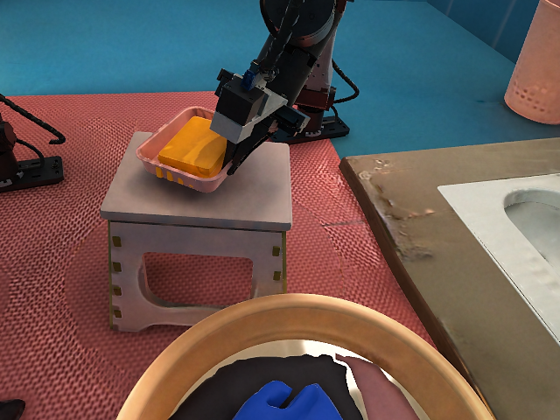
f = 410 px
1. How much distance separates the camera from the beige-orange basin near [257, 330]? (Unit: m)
0.492
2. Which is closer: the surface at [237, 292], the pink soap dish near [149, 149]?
pink soap dish near [149, 149]
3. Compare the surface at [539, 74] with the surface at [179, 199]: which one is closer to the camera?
surface at [179, 199]
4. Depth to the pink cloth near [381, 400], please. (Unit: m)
0.464
